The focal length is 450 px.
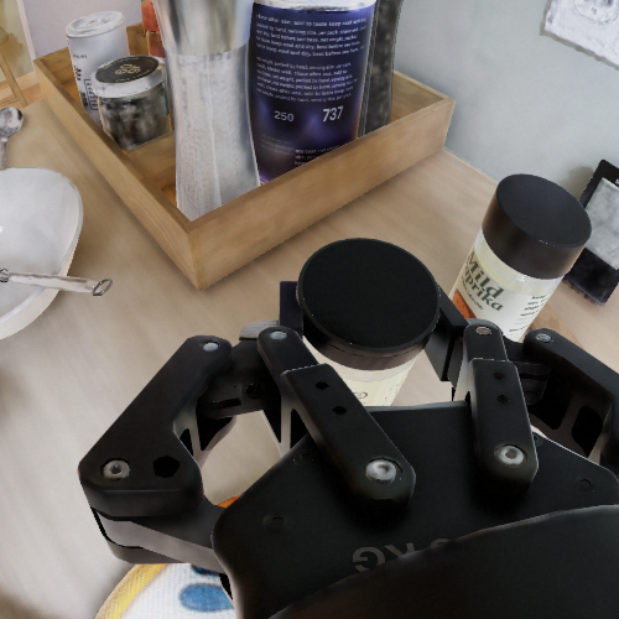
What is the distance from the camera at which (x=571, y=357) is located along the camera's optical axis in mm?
113

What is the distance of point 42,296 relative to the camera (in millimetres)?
207

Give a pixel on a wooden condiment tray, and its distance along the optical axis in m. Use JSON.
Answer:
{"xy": [203, 256], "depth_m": 0.252}

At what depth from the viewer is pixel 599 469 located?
78 mm

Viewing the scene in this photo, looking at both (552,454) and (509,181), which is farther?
(509,181)

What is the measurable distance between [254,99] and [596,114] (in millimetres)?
251

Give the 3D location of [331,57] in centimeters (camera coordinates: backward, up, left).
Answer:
(-23.2, 14.6, -1.4)

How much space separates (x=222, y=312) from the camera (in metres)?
0.265

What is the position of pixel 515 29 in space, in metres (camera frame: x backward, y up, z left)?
(-0.269, 0.208, -0.161)

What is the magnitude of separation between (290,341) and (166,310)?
0.165 metres

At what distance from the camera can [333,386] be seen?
0.096m

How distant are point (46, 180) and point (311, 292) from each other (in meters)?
0.224

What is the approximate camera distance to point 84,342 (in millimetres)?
245

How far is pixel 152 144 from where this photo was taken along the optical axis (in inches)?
11.04

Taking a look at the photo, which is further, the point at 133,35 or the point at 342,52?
the point at 133,35

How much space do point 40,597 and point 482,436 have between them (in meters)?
0.213

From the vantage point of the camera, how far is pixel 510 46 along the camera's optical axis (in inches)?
11.09

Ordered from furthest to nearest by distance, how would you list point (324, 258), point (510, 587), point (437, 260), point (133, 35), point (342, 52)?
point (133, 35), point (437, 260), point (342, 52), point (324, 258), point (510, 587)
